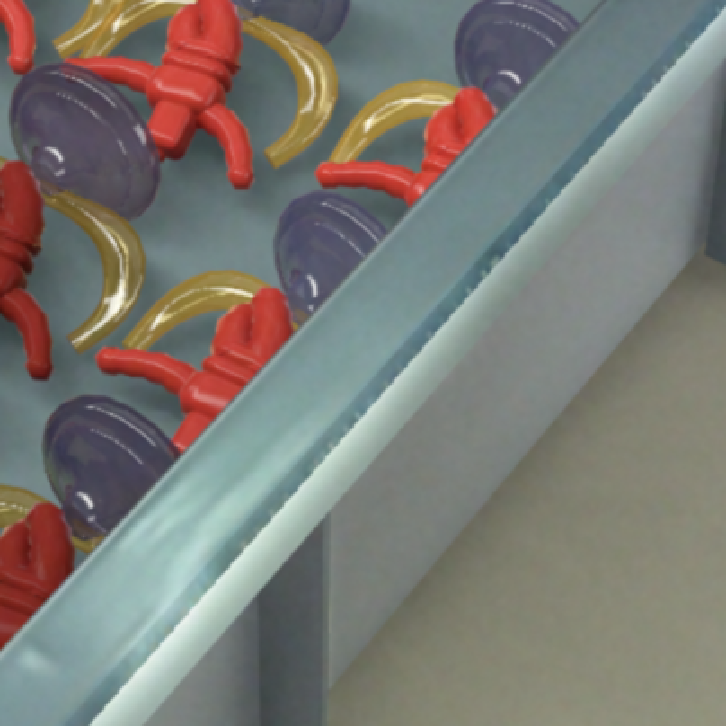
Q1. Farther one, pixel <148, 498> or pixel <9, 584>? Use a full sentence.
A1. Between pixel <148, 498> and pixel <9, 584>, the greater distance from the camera belongs to pixel <9, 584>.

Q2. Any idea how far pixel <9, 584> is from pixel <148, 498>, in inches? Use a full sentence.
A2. The vector from pixel <9, 584> to pixel <148, 498> has a length of 3.7 inches.

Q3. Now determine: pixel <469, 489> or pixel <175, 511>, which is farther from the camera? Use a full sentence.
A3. Comparing pixel <469, 489> with pixel <175, 511>, the object at greater depth is pixel <469, 489>.

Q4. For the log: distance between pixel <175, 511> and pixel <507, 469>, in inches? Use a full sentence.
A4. In the real scene, pixel <175, 511> and pixel <507, 469> are separated by 6.5 inches, point to point.

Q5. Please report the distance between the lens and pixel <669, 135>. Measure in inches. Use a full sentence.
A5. Along the camera's viewing axis, pixel <669, 135> is 25.5 inches out.

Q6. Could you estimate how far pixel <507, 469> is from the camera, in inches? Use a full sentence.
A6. The estimated depth of pixel <507, 469> from the camera is 25.9 inches.

